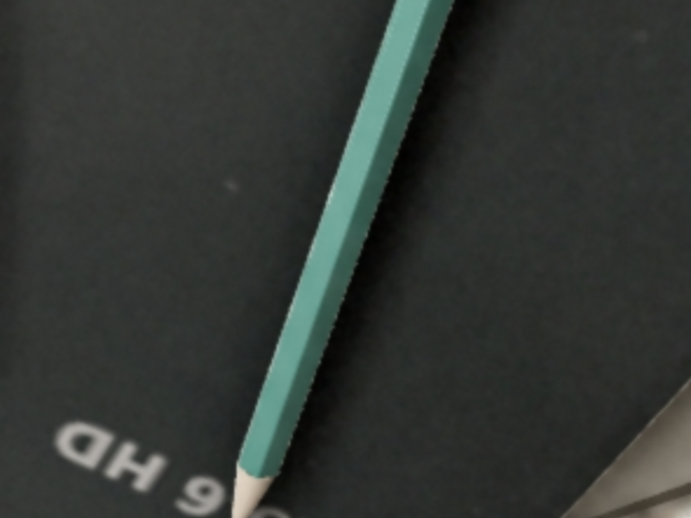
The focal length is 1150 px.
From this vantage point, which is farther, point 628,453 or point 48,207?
point 628,453

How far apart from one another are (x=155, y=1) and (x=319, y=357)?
0.058m

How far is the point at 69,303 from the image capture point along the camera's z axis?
0.592 ft

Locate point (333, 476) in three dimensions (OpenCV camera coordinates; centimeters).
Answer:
(-0.2, 3.7, 19.7)

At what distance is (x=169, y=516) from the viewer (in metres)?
0.202

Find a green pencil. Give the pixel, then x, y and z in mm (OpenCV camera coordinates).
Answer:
(312, 301), at (-5, 6, 171)

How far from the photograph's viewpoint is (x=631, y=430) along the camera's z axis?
19.1cm

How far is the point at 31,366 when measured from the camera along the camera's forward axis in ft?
0.612

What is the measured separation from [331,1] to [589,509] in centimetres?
12.0

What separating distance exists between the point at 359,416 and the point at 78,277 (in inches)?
1.99

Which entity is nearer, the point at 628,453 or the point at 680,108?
the point at 680,108

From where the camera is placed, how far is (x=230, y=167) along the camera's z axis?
168 mm

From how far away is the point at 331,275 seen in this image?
6.63 inches

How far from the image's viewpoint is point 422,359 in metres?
0.185

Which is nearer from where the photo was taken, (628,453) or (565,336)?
(565,336)

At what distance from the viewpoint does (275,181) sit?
16.9 cm

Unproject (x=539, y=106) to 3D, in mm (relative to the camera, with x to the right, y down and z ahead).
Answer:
(28, -22, 163)

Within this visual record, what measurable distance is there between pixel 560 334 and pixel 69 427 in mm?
83
